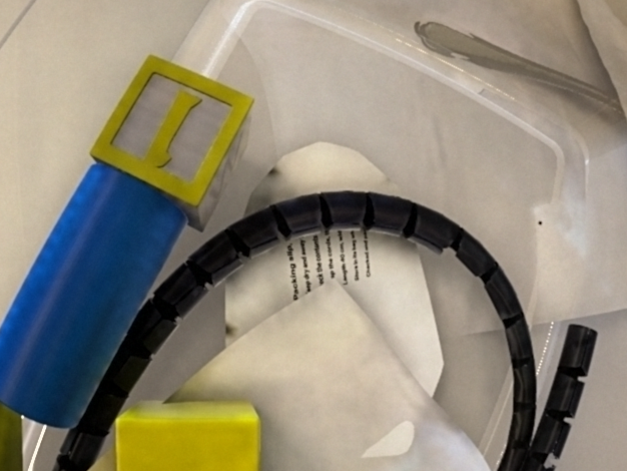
- Camera-to-blue cylinder block at (70, 344) range?
- In this image, the depth of the blue cylinder block at (70, 344) is roughly 8.5 centimeters.
- For this image, determine the depth of the letter block at (152, 123).
- From the viewpoint of this photo, the letter block at (152, 123) is 9.9 centimeters away.
- please estimate depth for the black segmented tube at (210, 260)
- The depth of the black segmented tube at (210, 260) is 11.2 centimeters.
- What depth does the camera see the point at (181, 469) at?
- Seen from the camera, the point at (181, 469) lies at a depth of 8.0 centimeters.
- At what distance from the camera does the point at (101, 343) appear?
- The point at (101, 343) has a depth from the camera of 9.1 centimeters.
- Length of the straight line joining the point at (208, 126) and the black segmented tube at (210, 260)?
- The distance separating the point at (208, 126) and the black segmented tube at (210, 260) is roughly 3.3 centimeters.
